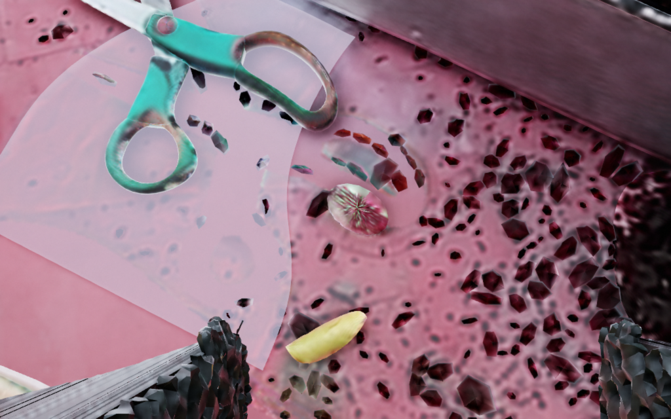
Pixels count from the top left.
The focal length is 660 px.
The left/right gap between the gripper fingers and the small oval disc measures 0.3 cm to the left.
Centering the tool tip on the small yellow plant fragment calls for a sideways translation of 1.3 cm to the left.
The lateral and vertical move bringing the gripper in line with the green handled scissors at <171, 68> is 7.8 cm to the left and 2.9 cm up.
The left/right displacement of pixel <340, 106> relative to the tool tip is 1.1 cm to the left.
In this image, pixel <516, 272> sits on the gripper's right.
Pixel <402, 4> sits 17.2 cm from the gripper's fingertips.
